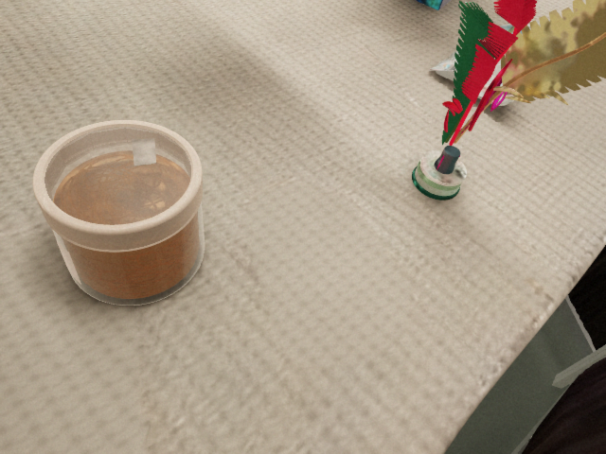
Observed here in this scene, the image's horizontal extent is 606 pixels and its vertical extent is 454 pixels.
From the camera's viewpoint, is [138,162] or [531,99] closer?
[138,162]

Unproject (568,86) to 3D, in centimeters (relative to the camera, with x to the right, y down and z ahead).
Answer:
(15.8, -8.4, 26.5)

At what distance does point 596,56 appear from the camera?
25.1 centimetres

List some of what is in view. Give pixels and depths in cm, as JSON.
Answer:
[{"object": "clear round jar", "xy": [90, 274], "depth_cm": 23.7}, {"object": "colourful feather shuttlecock", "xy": [545, 71], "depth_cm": 27.2}]

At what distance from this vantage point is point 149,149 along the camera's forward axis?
24.5cm

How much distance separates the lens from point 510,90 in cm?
28.2

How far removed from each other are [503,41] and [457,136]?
0.093m

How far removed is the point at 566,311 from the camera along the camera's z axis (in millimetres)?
1029

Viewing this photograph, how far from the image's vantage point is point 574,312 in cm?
101.2

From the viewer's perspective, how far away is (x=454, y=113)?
30.9cm

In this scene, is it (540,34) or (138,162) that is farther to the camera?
(540,34)

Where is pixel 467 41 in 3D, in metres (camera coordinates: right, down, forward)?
(0.102, -0.115, 0.275)

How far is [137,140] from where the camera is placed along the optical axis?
248 mm

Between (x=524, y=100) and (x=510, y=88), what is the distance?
0.011 meters

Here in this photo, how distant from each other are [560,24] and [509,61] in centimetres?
3.2

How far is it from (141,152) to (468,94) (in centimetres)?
20.7

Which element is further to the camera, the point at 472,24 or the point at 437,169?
the point at 437,169

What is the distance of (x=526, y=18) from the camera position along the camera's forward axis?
0.786 feet
